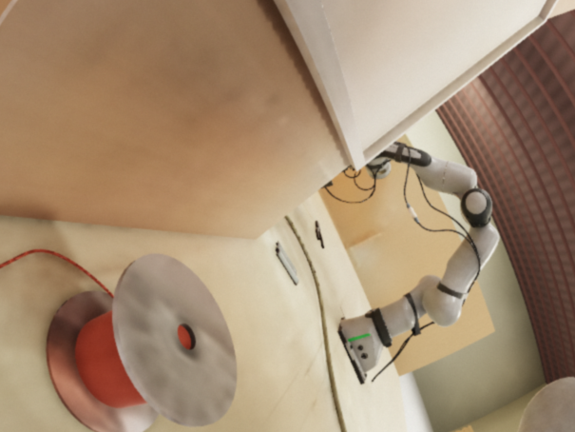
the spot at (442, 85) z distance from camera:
56 centimetres
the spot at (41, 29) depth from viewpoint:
10 centimetres
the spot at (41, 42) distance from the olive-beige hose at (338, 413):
75 centimetres
